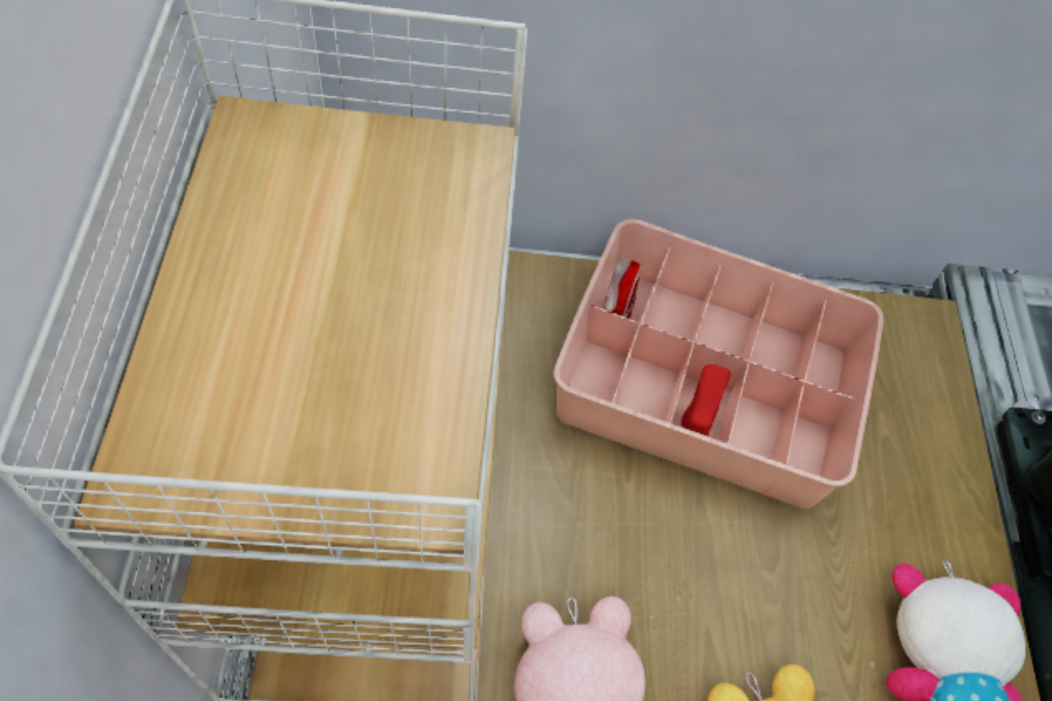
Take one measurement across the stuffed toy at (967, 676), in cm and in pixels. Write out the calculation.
Real size ≈ 11.1 cm
Opposite edges: (888, 676), (1015, 676)
Size in the image = 1015 − 888 = 127 px
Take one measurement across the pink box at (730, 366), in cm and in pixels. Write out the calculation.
Real size ≈ 31.3 cm
Opposite edges: (576, 313), (866, 414)
Size in the image = √((866 − 576)² + (414 − 313)²) = 307 px
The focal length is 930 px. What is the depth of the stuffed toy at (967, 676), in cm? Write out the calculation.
Distance from the camera = focal length × real size ÷ size in the image = 930 × 11.1 ÷ 127 = 81.3 cm
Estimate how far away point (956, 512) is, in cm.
97.9
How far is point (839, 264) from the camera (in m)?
1.16
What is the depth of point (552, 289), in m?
1.06
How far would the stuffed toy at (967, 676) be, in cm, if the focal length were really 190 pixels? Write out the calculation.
Distance from the camera = focal length × real size ÷ size in the image = 190 × 11.1 ÷ 127 = 16.6 cm
